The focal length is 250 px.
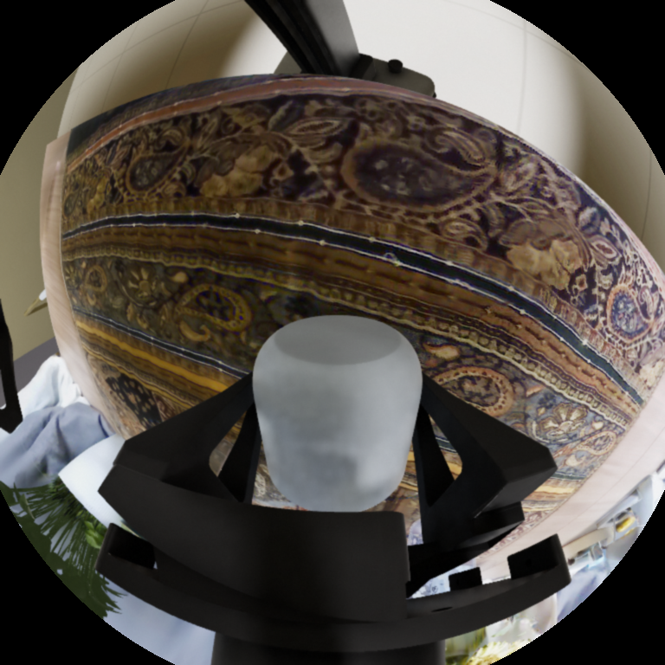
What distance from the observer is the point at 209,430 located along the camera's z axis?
0.063 metres

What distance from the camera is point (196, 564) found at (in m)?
0.028

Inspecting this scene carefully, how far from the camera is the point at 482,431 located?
0.057 metres

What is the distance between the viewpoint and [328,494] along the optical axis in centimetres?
8.1

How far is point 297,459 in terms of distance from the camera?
77mm

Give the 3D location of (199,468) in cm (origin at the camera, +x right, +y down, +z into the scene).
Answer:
(-3.6, 3.7, 5.6)

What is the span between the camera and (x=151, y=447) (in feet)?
0.156

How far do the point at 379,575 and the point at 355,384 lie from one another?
4.9cm

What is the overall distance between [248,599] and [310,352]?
2.70 inches

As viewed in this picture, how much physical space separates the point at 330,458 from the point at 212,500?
0.042 meters

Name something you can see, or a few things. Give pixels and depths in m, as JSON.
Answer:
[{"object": "white cup", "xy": [330, 407], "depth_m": 0.068}, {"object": "potted plant", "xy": [84, 470], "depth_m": 0.221}]

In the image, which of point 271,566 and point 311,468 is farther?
point 311,468

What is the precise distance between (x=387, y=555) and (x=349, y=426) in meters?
0.040

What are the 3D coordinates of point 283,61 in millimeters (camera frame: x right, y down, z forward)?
(-146, -807, 433)

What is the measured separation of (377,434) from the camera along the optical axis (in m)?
0.072

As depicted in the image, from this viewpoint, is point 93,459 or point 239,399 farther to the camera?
point 93,459

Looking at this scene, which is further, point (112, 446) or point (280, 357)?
point (112, 446)

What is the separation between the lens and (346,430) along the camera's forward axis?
6.9 cm
